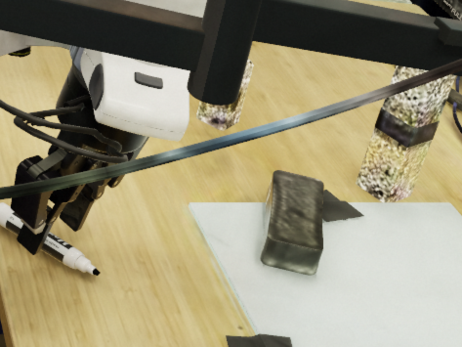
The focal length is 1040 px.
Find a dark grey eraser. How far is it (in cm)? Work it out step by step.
Pixel: (305, 232)
Edge pixels: (264, 219), (322, 225)
Size in pixels = sqrt((322 - 264)^2 + (225 - 219)^2) = 58 px
Physical size: about 5.5 cm
Depth = focal length * physical size / size in pixels = 1040 * 5.5 / 58 = 98.6 cm
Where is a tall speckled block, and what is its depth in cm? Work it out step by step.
Pixel: (386, 158)
Edge pixels: (375, 123), (430, 143)
Size in pixels = sqrt((430 - 375)^2 + (143 - 123)^2) = 59 px
Physical size: about 6.1 cm
Depth = focal length * physical size / size in pixels = 1040 * 6.1 / 59 = 107.5 cm
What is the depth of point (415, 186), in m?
1.132
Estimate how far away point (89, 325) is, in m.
0.821
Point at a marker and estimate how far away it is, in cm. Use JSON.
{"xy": [62, 253], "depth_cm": 87.2}
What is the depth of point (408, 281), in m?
0.963
